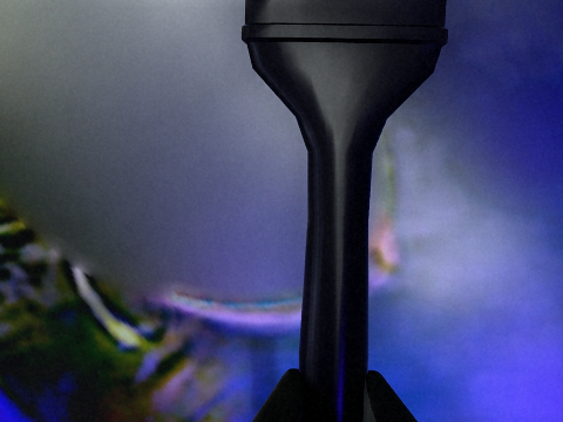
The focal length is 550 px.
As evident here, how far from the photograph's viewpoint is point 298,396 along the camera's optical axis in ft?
0.296

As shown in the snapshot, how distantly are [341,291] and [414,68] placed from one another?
0.129ft

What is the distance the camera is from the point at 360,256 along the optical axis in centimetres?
9.5

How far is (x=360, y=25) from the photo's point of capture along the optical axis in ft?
0.291

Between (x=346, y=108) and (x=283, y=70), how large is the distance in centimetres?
1.2

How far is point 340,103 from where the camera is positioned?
9.1 cm

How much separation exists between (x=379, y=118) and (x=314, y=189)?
0.63 inches

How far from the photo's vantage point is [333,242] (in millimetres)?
94

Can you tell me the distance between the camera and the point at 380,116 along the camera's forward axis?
9.2cm

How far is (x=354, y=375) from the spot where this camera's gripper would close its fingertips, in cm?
1.3

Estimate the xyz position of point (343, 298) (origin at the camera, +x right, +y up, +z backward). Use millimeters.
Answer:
(11, -15, -95)

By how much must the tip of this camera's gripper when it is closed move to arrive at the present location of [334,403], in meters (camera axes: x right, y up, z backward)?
(0.000, 0.002, 0.010)

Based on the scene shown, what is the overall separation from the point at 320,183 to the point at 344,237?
1.0 centimetres

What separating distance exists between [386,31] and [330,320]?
0.049m

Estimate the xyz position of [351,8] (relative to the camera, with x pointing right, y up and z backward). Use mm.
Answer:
(11, 33, -89)

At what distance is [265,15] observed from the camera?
9.1 centimetres

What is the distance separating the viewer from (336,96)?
9.1cm

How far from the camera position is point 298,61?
0.298 ft

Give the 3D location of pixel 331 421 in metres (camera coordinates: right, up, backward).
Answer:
(0.009, -0.037, -0.098)

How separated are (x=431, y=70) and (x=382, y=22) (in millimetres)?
11
